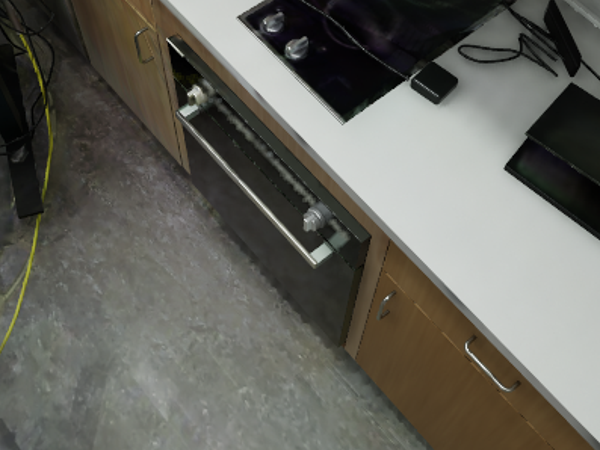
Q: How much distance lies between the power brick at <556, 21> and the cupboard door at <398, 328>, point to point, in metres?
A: 0.67 m
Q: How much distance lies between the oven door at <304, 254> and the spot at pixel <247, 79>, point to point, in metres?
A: 0.37 m
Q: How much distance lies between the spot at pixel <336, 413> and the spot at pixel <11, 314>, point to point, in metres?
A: 0.89 m
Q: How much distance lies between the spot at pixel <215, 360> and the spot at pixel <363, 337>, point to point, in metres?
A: 0.46 m
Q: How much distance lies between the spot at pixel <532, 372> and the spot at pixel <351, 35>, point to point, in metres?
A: 0.68 m
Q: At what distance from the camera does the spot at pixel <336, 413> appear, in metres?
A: 2.08 m
